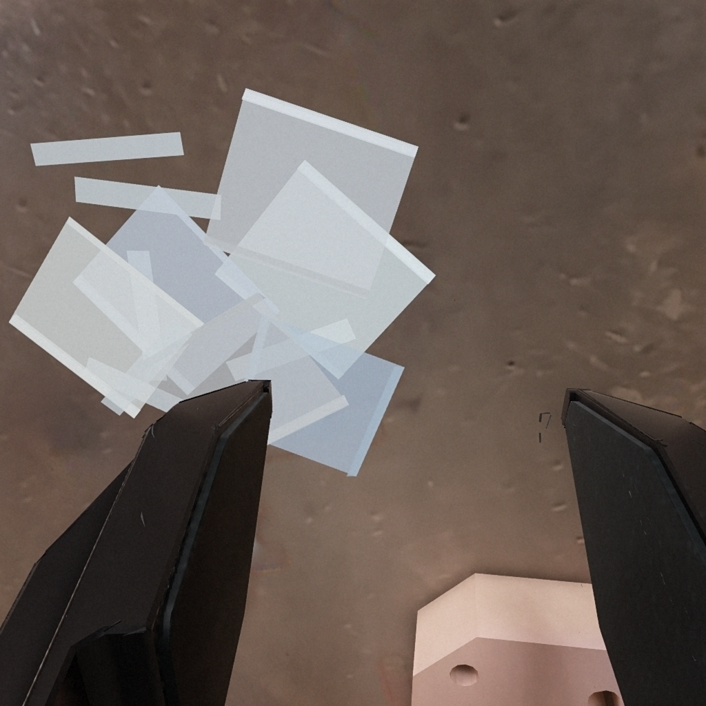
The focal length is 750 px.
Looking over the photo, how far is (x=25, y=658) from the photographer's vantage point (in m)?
0.060

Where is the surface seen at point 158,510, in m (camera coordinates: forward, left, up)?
(0.066, 0.017, -0.014)

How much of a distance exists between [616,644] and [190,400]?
0.056 m

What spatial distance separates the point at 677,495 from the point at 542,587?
0.124 metres

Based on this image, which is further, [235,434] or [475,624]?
[475,624]

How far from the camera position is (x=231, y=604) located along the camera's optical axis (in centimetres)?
8.1

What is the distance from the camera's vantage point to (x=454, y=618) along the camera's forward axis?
0.181 meters

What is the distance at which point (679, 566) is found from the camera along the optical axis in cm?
6.7

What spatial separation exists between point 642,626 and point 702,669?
0.044 ft

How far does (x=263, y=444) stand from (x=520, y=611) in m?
0.104

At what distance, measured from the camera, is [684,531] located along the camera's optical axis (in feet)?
0.217

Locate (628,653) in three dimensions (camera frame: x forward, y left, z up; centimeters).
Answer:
(7.9, -2.9, -3.2)

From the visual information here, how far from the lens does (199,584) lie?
0.217ft

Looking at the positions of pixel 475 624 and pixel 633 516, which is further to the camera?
pixel 475 624

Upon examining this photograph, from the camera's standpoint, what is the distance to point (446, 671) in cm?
17.4

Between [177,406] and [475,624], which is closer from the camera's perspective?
[177,406]

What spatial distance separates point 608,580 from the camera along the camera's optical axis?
8.6cm
